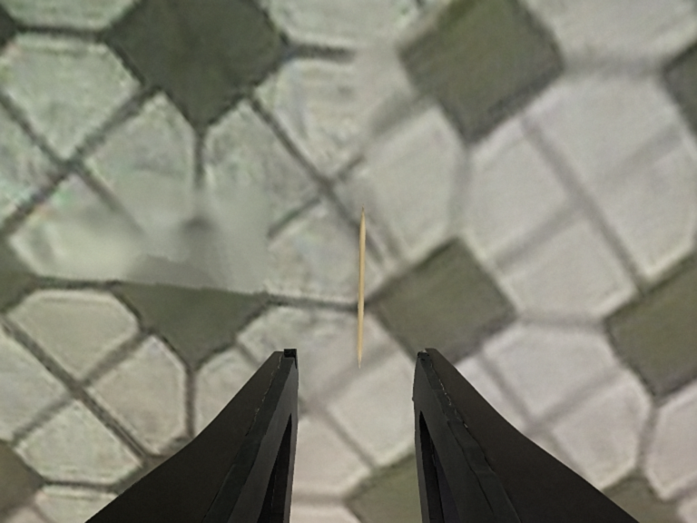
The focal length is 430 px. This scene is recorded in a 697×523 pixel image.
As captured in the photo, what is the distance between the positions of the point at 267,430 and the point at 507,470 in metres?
0.034

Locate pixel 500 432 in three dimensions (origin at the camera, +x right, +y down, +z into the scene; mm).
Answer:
(22, 25, 62)

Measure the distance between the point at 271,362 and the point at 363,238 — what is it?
2.74 inches

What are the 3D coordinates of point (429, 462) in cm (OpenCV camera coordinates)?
(1.6, 4.1, 8.7)

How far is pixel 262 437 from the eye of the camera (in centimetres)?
6.2

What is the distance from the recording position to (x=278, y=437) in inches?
2.91

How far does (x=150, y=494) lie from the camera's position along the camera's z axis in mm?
51

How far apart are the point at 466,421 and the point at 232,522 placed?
1.41 inches

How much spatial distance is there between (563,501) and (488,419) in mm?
18

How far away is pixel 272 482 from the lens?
0.275 ft

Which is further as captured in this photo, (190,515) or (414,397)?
(414,397)

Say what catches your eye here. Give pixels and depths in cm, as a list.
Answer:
- wooden toothpick (361, 251): 15.1 cm

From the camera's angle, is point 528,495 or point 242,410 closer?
point 528,495

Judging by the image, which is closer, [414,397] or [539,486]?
[539,486]

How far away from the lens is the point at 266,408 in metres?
0.072

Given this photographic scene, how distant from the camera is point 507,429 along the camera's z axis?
6.3 cm

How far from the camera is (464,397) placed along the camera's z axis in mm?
74

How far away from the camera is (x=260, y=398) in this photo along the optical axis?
0.246ft
